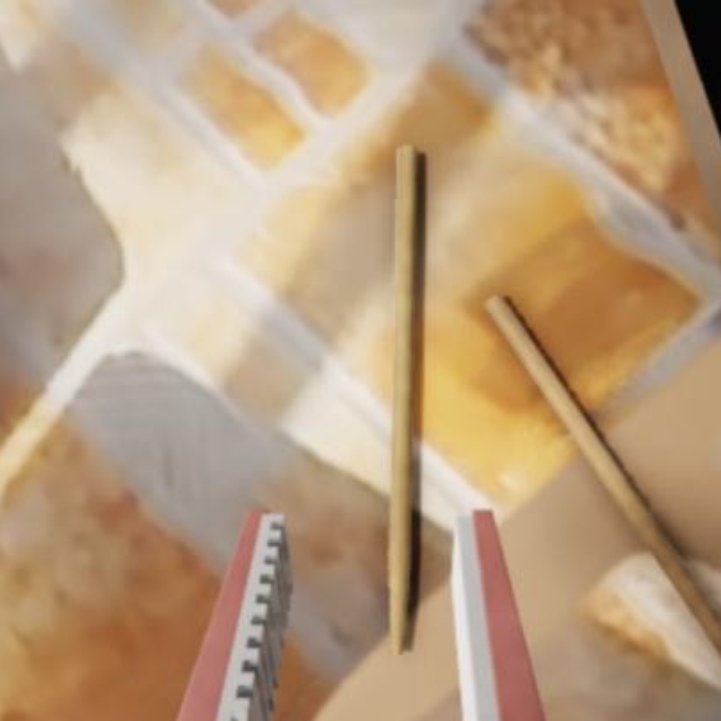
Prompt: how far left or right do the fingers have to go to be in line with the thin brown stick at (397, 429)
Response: About 6 mm right, I think.

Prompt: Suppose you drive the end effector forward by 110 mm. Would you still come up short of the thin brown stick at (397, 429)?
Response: No.

